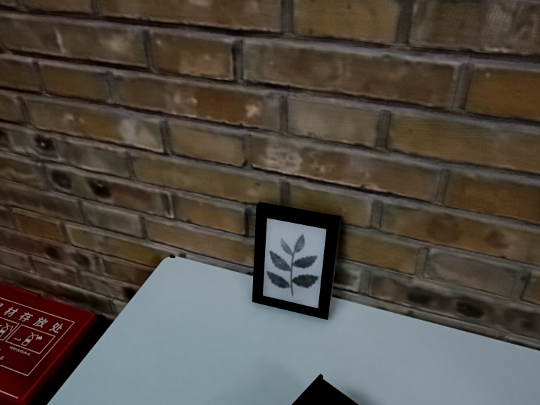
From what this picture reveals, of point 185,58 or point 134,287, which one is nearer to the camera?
point 185,58

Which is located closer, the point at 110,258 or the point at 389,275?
the point at 389,275

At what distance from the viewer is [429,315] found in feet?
2.245

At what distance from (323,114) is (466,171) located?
0.172 metres

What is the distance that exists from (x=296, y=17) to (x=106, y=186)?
422 mm

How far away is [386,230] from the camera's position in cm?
62.6

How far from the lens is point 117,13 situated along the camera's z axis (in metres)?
0.591

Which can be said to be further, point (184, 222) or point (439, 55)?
point (184, 222)

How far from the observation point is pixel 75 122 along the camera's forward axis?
72.2 cm

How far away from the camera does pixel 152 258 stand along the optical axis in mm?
838

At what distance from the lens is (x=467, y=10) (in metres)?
0.455

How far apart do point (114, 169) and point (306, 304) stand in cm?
35.3

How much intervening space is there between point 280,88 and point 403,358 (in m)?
0.378

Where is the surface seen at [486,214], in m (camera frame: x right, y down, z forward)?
(0.253, 0.014, 0.571)

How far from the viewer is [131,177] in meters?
0.750

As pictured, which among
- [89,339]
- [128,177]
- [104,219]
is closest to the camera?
[128,177]

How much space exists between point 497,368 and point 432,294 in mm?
118

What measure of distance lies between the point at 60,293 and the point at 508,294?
2.768ft

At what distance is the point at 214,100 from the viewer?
0.611m

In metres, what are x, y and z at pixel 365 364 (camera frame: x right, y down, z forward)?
(0.123, 0.209, 0.631)

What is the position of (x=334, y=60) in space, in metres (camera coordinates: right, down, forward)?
(0.069, -0.153, 0.528)

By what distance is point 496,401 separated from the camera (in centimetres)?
58.5

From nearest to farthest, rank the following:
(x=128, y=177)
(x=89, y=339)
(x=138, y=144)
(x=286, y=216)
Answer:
(x=286, y=216)
(x=138, y=144)
(x=128, y=177)
(x=89, y=339)
